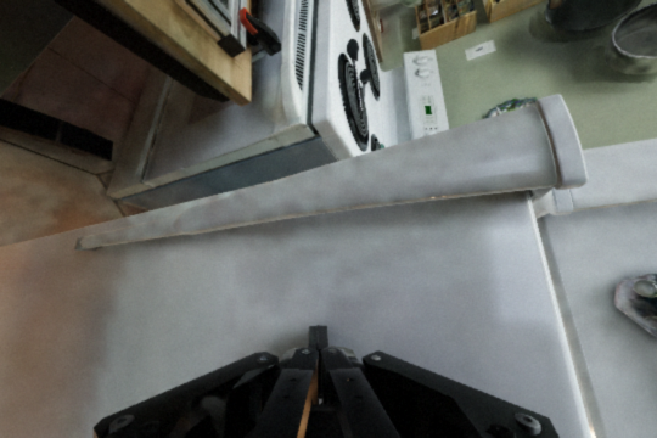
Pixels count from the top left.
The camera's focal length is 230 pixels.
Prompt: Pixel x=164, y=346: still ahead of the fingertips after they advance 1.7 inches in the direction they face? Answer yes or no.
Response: yes

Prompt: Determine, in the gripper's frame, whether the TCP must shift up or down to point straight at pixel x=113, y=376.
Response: down

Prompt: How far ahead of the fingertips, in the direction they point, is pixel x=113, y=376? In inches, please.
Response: 4.3 inches

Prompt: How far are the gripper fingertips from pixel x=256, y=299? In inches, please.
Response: 2.4 inches

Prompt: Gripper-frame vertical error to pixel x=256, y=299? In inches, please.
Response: up 0.7 inches

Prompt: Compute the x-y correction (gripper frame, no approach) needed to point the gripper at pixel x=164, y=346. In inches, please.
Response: left 5.6 inches, down 1.4 inches

